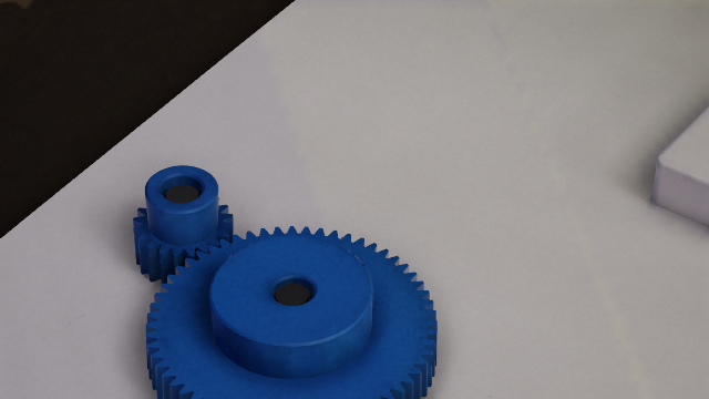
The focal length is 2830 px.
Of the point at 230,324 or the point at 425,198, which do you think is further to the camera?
the point at 425,198

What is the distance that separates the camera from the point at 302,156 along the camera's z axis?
0.66 meters

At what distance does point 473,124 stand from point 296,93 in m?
0.04

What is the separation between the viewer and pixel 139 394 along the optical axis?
597 millimetres

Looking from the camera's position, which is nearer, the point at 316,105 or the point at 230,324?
the point at 230,324

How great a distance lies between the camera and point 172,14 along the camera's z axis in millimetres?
708

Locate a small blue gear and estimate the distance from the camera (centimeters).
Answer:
(166, 233), 61.6 centimeters

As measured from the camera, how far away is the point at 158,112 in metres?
0.67

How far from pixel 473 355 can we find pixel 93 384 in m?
0.08

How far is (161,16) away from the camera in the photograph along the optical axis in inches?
27.85

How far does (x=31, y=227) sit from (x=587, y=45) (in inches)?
5.73

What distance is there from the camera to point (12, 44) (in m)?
0.70

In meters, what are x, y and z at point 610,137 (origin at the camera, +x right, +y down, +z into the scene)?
(0.060, -0.014, 0.661)

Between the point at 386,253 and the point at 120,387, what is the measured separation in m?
0.07

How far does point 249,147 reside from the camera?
658mm

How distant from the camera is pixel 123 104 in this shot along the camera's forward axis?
68.1 cm

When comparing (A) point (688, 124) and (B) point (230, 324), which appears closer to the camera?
(B) point (230, 324)

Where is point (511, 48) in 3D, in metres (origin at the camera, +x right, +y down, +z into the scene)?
(0.038, -0.037, 0.687)
